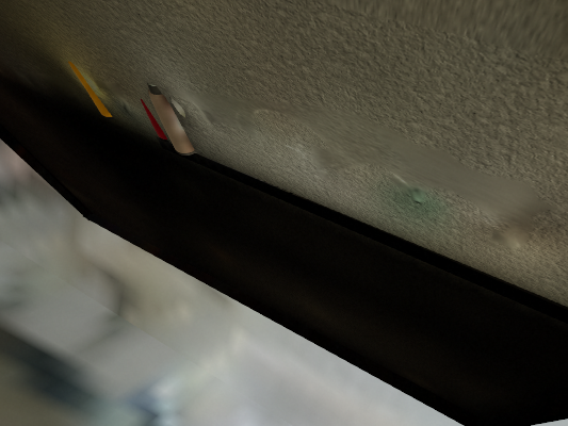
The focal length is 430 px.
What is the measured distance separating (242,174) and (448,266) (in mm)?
302

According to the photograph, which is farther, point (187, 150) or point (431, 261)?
point (187, 150)

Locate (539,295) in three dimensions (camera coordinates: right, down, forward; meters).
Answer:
(0.286, 0.092, 0.484)

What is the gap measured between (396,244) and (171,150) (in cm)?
37.9

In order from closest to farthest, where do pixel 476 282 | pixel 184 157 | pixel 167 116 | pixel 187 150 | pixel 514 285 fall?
pixel 514 285, pixel 476 282, pixel 167 116, pixel 187 150, pixel 184 157

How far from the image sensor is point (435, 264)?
0.543 meters

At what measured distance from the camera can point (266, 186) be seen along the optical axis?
0.613 meters

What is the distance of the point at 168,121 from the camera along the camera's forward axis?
58.6 cm

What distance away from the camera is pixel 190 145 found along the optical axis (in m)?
0.630

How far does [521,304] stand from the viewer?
51.2 cm

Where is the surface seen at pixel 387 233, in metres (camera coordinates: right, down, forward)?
(0.130, 0.026, 0.544)

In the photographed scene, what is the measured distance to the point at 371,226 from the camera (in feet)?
1.809

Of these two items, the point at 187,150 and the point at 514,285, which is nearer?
the point at 514,285

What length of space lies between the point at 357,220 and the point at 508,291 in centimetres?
19.3

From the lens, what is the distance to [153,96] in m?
0.552

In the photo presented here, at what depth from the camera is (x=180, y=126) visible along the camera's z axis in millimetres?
596

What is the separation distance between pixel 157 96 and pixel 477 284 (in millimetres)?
464

